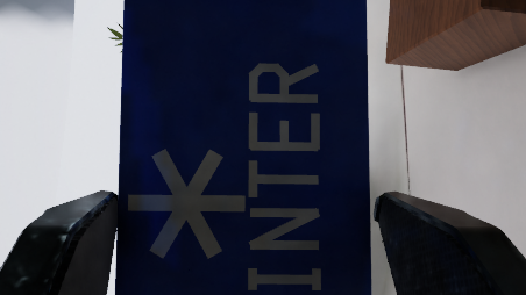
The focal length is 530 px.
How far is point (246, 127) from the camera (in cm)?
10.1
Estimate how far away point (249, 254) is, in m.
0.099
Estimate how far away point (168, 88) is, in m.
0.101
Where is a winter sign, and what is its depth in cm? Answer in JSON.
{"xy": [201, 149], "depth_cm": 10.0}
